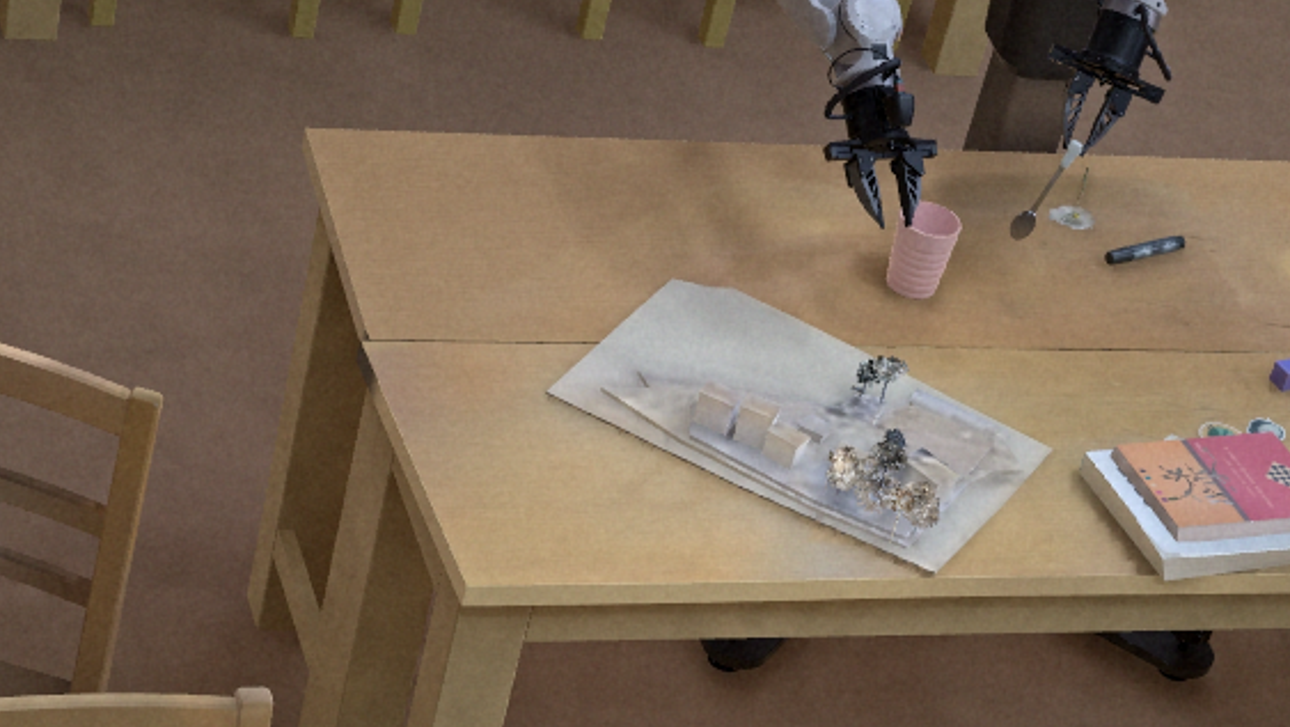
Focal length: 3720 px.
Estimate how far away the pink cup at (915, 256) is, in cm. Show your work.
Real span ≈ 12.4 cm
Edge pixels: (900, 295), (936, 204)
Span in pixels = √((936 - 900)² + (295 - 204)²) = 98 px
Distance from the camera = focal length · real span / span in pixels = 3720 · 12.4 / 98 = 470.7 cm
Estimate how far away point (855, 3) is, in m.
4.503
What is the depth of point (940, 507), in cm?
433.9
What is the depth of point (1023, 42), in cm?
495.7
